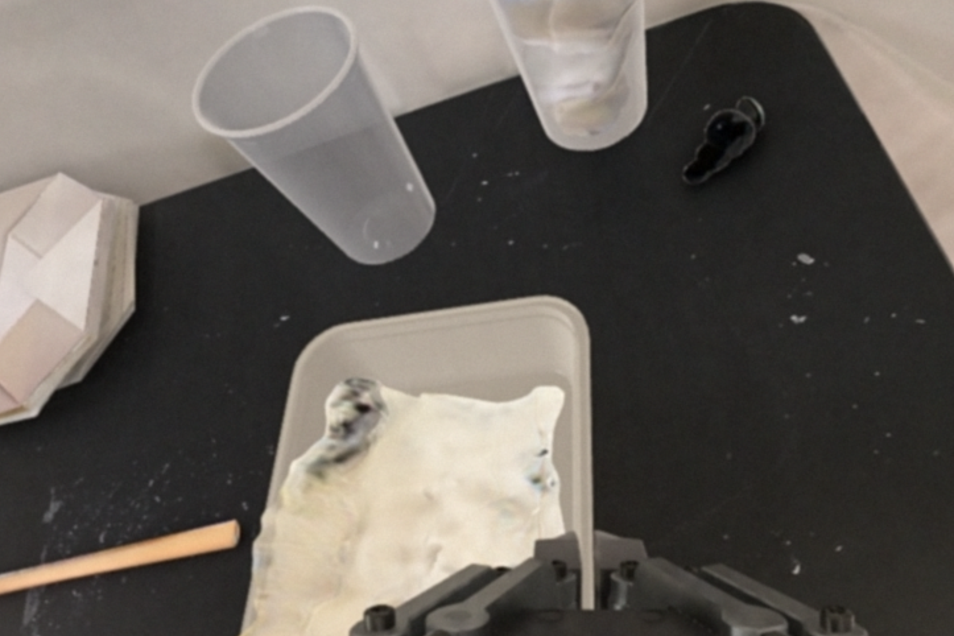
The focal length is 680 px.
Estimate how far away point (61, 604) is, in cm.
35.0
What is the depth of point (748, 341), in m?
0.320
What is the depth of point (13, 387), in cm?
39.2
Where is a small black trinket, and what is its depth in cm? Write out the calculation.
Location: (730, 124)
Endpoints: (683, 171), (759, 106)
Apparent span = √((759 − 683)² + (171 − 106)²) = 100 px
True span ≈ 5.0 cm
Distance from the camera = focal length × true span ÷ apparent span = 680 × 5.0 ÷ 100 = 34.0 cm
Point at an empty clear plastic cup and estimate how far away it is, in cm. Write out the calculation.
Location: (285, 89)
Endpoints: (279, 190), (374, 83)
Apparent span = √((374 − 279)² + (190 − 83)²) = 143 px
True span ≈ 7.0 cm
Distance from the camera = focal length × true span ÷ apparent span = 680 × 7.0 ÷ 143 = 33.3 cm
